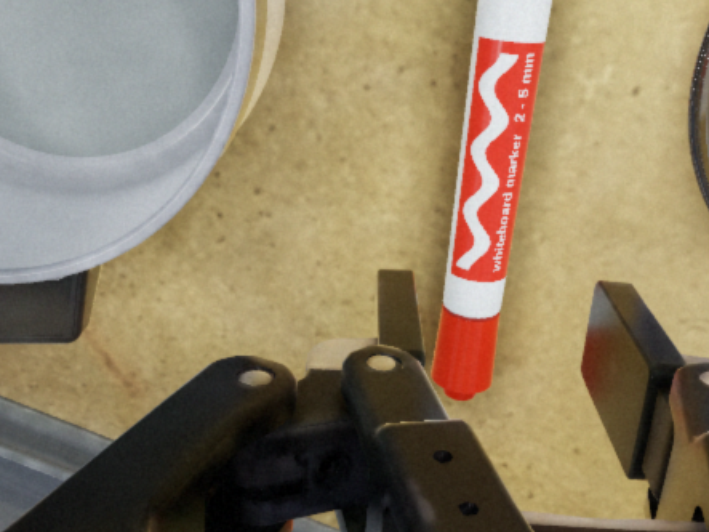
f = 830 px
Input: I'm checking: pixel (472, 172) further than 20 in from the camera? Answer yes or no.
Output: No
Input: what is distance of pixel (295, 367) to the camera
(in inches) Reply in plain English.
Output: Approximately 10.2 in.
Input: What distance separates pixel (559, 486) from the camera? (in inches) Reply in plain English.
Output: I'd say 10.5 in.
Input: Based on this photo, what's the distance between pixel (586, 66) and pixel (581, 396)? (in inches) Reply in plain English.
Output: Roughly 3.9 in in a straight line.
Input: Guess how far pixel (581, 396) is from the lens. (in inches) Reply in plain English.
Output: Maybe 10.0 in.
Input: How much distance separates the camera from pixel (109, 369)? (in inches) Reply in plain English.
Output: Its depth is about 10.4 in.
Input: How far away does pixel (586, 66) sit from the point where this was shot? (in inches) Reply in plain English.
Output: The depth is 8.6 in.
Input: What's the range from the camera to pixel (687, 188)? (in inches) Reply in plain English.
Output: I'd say 9.0 in.
